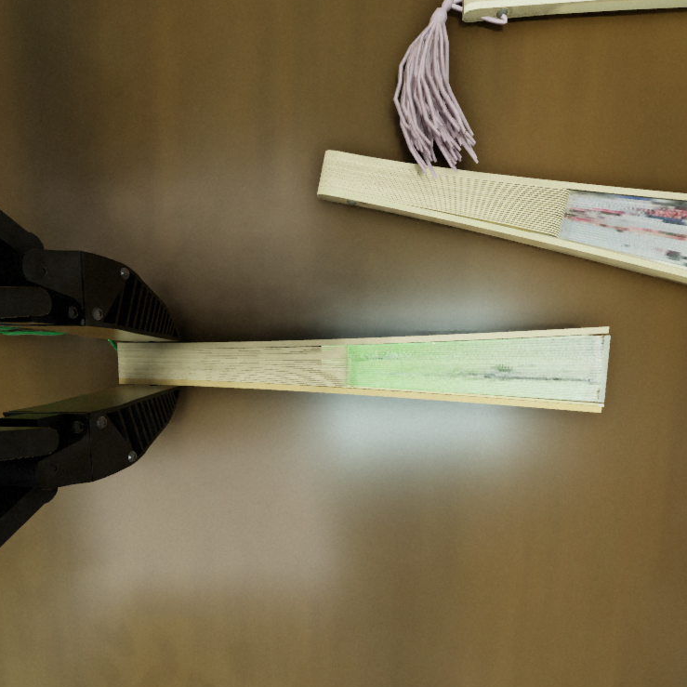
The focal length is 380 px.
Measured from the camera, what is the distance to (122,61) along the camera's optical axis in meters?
0.193

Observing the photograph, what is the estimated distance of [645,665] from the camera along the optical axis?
0.561 ft

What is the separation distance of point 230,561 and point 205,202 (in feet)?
0.591

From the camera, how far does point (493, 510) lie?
17.7 centimetres

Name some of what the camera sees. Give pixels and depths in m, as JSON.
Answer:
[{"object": "green folding fan", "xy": [397, 372], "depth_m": 0.162}]

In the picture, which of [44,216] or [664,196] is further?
[44,216]

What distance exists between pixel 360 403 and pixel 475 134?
0.131m

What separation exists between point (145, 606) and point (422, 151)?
0.854 ft

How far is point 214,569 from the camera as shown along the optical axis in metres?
0.183

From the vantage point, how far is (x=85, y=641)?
0.186 metres

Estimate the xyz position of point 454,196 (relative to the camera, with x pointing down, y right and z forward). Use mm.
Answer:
(-60, 47, 173)

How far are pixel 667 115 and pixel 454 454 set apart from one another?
0.170 metres

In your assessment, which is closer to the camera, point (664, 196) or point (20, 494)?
point (20, 494)

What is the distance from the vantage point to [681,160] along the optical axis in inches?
7.00

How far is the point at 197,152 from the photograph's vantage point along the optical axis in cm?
19.0

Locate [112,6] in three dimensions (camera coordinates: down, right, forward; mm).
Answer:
(-153, -108, 194)

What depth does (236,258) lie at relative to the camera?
7.37 inches

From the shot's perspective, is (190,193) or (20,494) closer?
(20,494)
